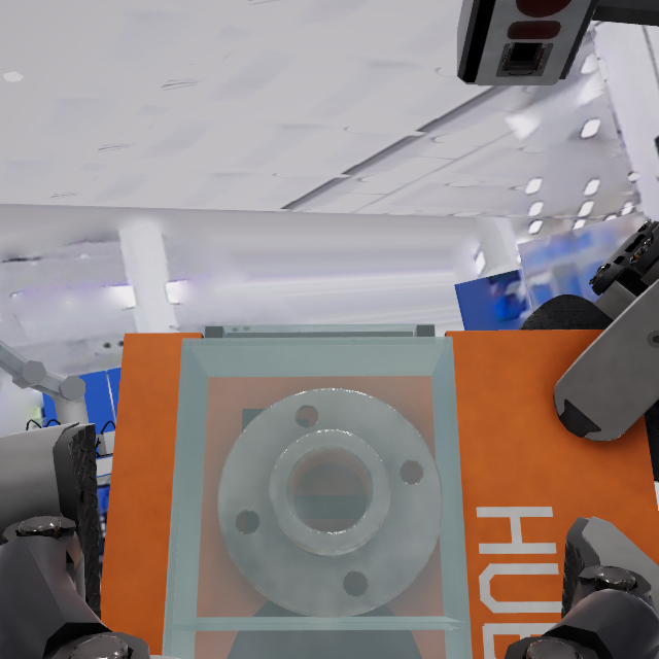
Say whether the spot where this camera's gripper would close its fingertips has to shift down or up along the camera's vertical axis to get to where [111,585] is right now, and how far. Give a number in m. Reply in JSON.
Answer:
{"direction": "down", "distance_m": 0.021}

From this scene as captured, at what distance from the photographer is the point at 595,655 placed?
6.9cm

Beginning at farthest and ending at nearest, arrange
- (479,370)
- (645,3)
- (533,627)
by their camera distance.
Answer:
(645,3)
(479,370)
(533,627)

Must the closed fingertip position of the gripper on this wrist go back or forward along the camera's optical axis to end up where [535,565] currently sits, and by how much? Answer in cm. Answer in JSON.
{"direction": "forward", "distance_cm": 3.2}

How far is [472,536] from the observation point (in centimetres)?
18.7

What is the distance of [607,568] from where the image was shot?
9.8 cm

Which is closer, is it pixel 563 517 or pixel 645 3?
pixel 563 517

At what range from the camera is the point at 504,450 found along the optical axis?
0.19 m

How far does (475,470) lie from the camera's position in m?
0.19

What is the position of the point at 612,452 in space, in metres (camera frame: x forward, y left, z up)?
(0.194, -0.075, -0.032)

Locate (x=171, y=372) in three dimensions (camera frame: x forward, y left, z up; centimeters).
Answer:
(20.2, 4.4, -1.2)

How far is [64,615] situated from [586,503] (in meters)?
0.15

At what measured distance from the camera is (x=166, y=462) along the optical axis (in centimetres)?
19.4

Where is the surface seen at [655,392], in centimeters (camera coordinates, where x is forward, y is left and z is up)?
(18.6, -8.2, -1.6)

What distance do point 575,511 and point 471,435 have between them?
0.03 meters

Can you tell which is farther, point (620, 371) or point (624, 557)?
point (620, 371)

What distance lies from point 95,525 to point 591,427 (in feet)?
0.42

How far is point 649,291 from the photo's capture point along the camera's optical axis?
0.18 metres

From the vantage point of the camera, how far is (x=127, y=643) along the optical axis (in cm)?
7.0

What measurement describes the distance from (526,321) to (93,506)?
0.13 metres

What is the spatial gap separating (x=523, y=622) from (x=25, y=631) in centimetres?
14.1

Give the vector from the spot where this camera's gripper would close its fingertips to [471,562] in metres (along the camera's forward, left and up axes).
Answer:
(0.033, -0.035, -0.016)

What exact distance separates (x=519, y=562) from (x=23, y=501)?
0.13 metres

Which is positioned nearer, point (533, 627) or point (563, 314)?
point (533, 627)

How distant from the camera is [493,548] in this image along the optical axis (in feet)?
0.61

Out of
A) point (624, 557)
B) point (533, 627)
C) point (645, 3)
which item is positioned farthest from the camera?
point (645, 3)

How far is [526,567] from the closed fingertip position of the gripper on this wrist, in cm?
6.1
